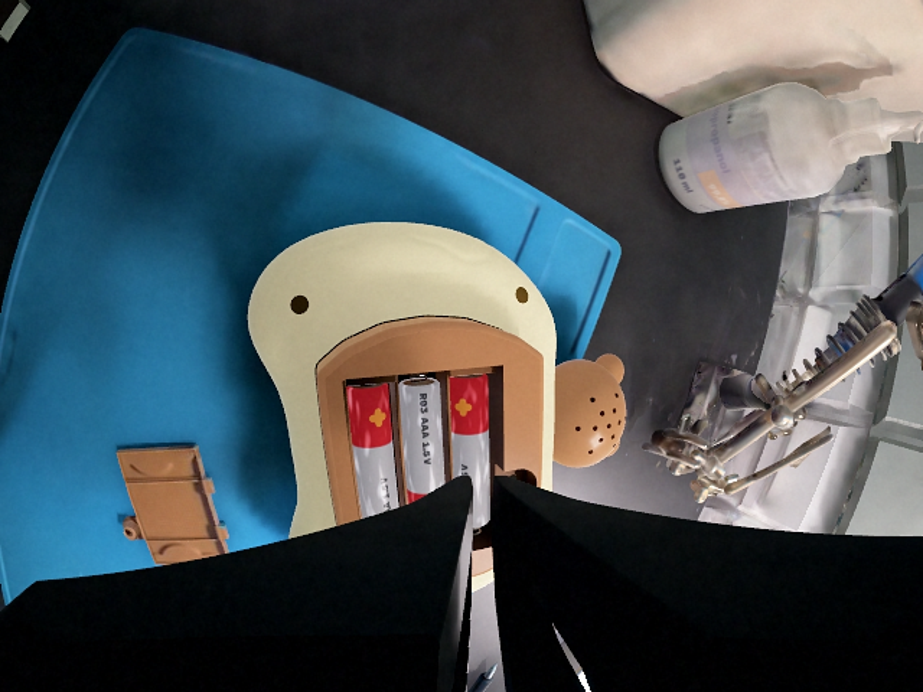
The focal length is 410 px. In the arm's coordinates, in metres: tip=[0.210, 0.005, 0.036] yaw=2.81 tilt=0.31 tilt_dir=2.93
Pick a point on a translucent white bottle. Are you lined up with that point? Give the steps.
Translucent white bottle: pixel (731, 170)
Spot straight below the gripper: (450, 464)
Offset right in the picture ≈ 0.120 m
Offset up in the picture ≈ 0.096 m
Picture right, in the arm's axes = (cos(yaw), sin(yaw)) = (cos(2.81), sin(2.81)) = (-0.946, 0.326)
Picture up, in the arm's axes = (-sin(yaw), cos(yaw)) = (-0.326, -0.946)
Move = offset right · picture right + offset up · picture up = 0.120 · (-0.946, 0.326) + 0.096 · (-0.326, -0.946) = (-0.145, -0.052) m
Goal = tip + move = (0.210, 0.005) + (-0.145, -0.052) = (0.065, -0.047) m
Distance to move = √((-0.145)² + (-0.052)²) = 0.154 m
Lined up (within 0.02 m)? 0.154 ≥ 0.02, so no
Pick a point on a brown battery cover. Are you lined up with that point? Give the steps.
Brown battery cover: pixel (183, 522)
Spot straight below the gripper: (450, 464)
Offset right in the picture ≈ -0.092 m
Offset up in the picture ≈ -0.037 m
Picture right, in the arm's axes = (cos(yaw), sin(yaw)) = (cos(2.81), sin(2.81)) = (-0.946, 0.326)
Picture up, in the arm's axes = (-sin(yaw), cos(yaw)) = (-0.326, -0.946)
Move = offset right · picture right + offset up · picture up = -0.092 · (-0.946, 0.326) + (-0.037) · (-0.326, -0.946) = (0.099, 0.005) m
Goal = tip + move = (0.210, 0.005) + (0.099, 0.005) = (0.309, 0.010) m
Distance to move = √(0.099² + 0.005²) = 0.099 m
Lined up (within 0.02 m)? 0.099 ≥ 0.02, so no
